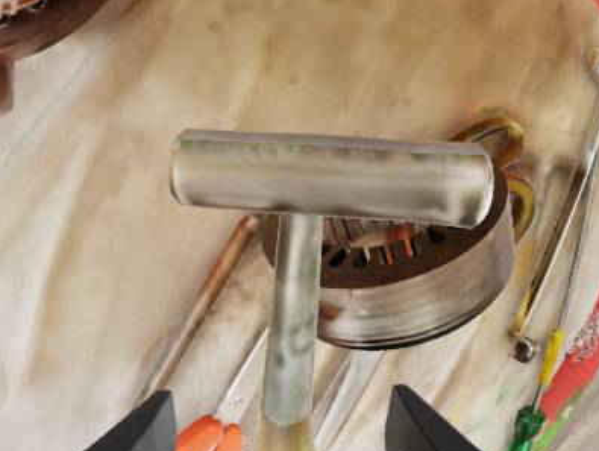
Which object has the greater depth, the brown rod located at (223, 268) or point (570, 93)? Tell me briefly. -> Point (570, 93), I'd say.
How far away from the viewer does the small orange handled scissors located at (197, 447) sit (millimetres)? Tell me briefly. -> Close to 265 millimeters.
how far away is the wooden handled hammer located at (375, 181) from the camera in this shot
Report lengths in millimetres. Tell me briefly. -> The depth is 105 millimeters.
